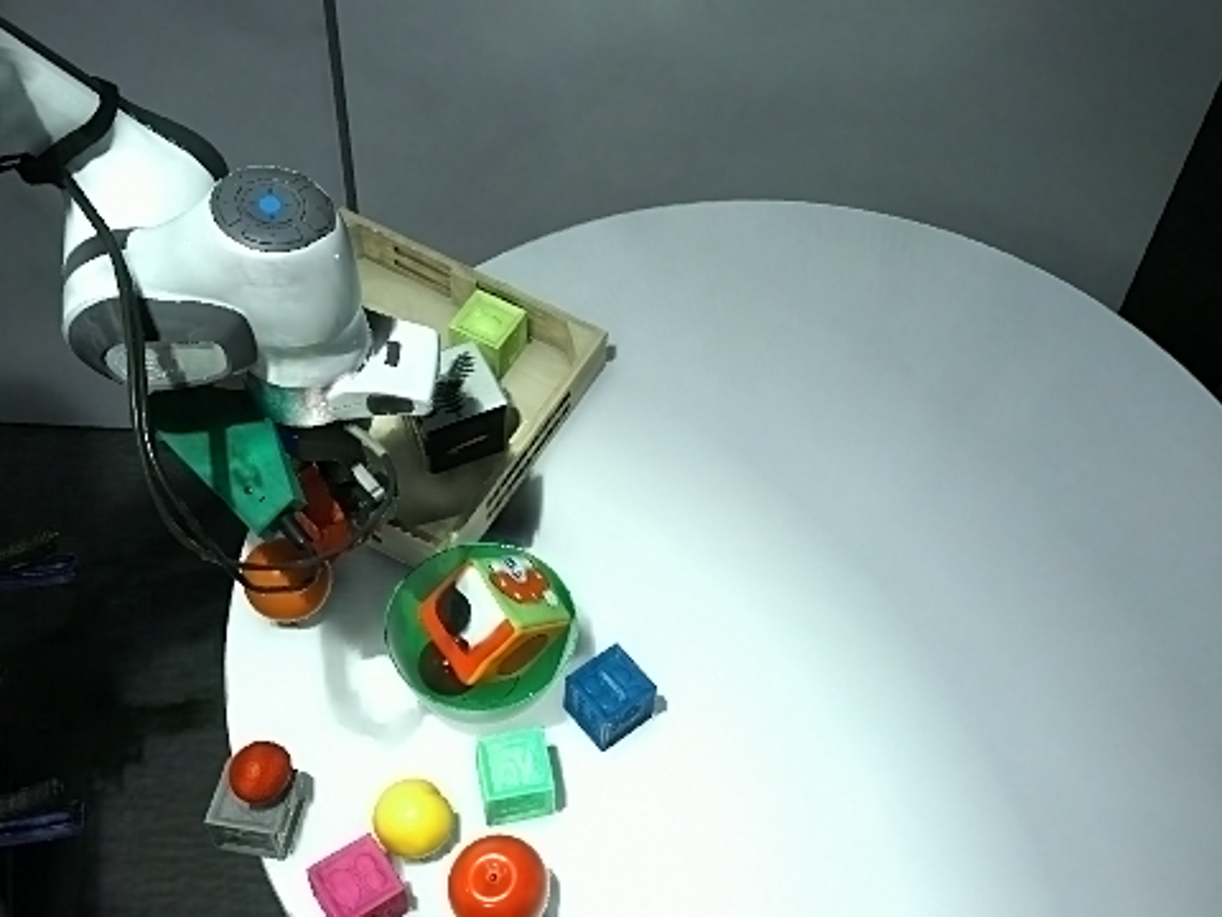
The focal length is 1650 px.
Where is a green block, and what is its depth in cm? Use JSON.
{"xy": [515, 757], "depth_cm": 129.0}
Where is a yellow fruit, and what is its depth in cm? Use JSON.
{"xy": [416, 821], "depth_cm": 124.9}
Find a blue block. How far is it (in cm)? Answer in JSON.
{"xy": [602, 706], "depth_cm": 132.6}
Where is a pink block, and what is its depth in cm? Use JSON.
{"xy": [360, 885], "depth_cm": 121.7}
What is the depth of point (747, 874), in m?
1.317
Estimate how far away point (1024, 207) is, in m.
2.017
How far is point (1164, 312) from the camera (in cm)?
219.6
